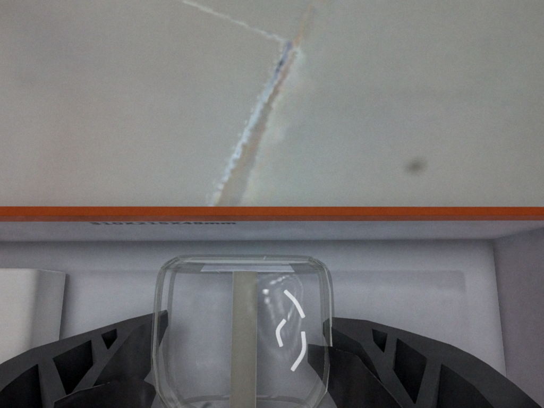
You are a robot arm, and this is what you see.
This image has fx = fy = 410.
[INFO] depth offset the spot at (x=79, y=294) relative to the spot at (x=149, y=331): 30 mm
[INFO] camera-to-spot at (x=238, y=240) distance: 143 mm
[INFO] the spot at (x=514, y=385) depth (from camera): 73 mm
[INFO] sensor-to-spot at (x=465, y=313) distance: 143 mm
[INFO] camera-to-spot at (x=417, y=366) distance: 86 mm
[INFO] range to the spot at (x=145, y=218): 101 mm
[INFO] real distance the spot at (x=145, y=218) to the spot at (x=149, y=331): 30 mm
